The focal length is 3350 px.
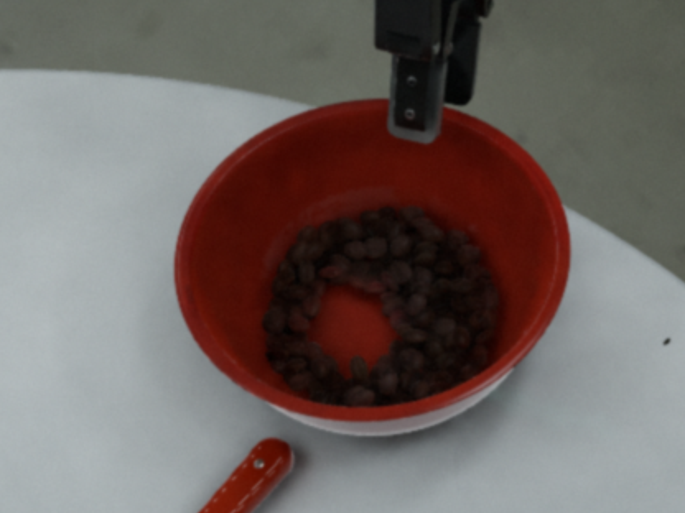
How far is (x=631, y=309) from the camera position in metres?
1.416

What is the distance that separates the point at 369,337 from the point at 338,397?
1.45 inches

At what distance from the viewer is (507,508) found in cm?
136.4

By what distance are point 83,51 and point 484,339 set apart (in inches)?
44.20

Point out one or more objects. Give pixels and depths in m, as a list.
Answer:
- spoon [247,489]: 1.367 m
- beans [479,311]: 1.405 m
- red bowl [237,196]: 1.415 m

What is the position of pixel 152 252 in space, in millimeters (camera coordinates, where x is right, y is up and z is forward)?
(-83, 2, 1456)

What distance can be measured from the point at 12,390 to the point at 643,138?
40.71 inches

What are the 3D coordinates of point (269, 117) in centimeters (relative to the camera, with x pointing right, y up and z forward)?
(-3.3, 6.2, 149.4)

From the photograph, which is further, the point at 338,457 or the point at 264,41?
the point at 264,41

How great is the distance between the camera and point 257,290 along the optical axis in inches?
56.04

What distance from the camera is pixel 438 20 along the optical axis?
1.343 meters

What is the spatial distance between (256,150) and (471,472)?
0.165m

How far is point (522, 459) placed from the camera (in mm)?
1377

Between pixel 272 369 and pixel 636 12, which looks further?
pixel 636 12

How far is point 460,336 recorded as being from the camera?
139.6 centimetres

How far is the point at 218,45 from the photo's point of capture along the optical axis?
8.091 ft

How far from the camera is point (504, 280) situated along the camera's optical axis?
1.414 m
